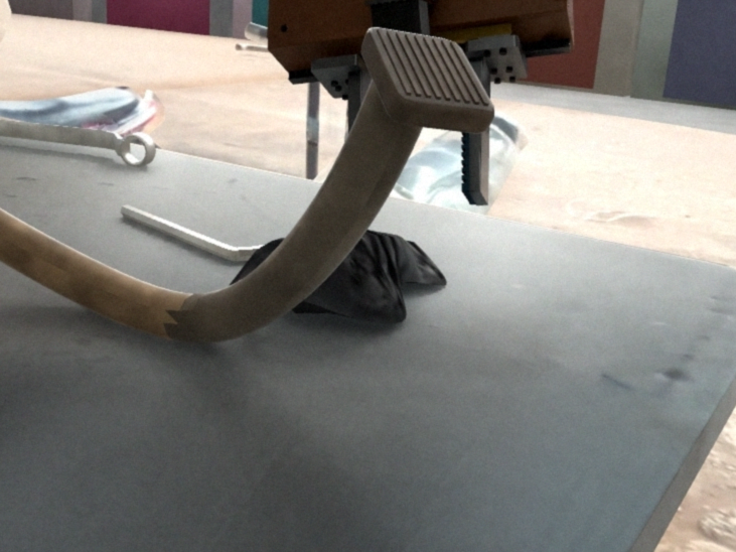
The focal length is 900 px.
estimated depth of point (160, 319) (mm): 363
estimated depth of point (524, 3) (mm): 440
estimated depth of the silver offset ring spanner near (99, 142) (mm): 709
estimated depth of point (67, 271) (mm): 385
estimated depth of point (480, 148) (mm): 441
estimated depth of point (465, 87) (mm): 266
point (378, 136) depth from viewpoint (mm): 272
